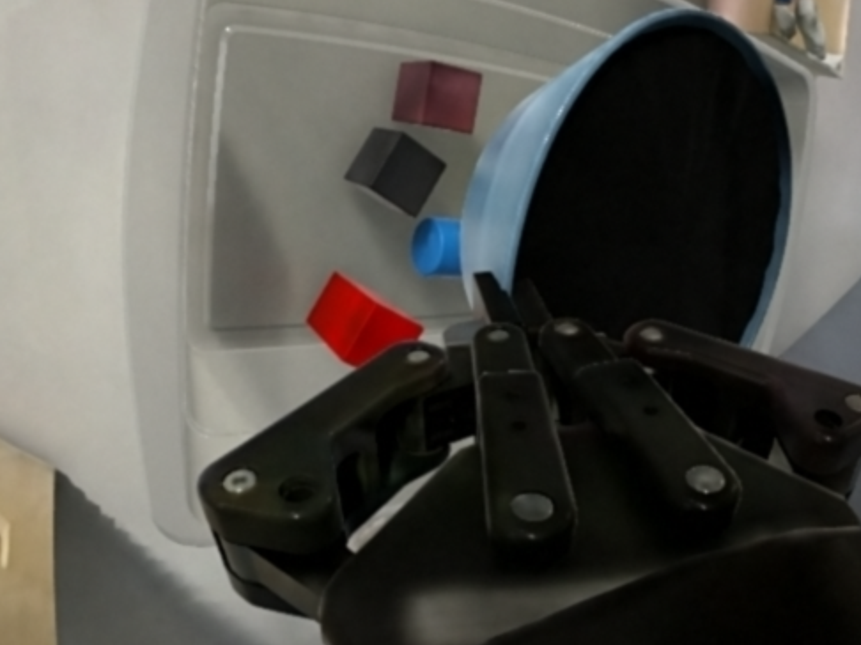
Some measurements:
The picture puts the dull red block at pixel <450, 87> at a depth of 0.252 meters.
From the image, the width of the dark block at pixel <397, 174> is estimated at 0.038 meters.
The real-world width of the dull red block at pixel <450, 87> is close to 0.038 meters.
